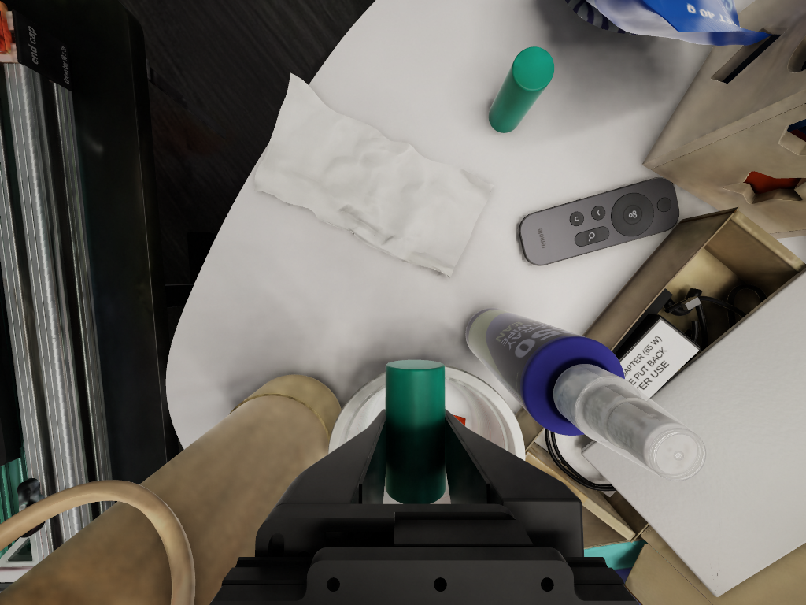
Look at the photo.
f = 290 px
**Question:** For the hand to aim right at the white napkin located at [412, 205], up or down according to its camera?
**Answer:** Up

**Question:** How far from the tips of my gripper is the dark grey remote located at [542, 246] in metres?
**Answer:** 0.202 m

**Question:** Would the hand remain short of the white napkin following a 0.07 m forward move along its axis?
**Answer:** Yes

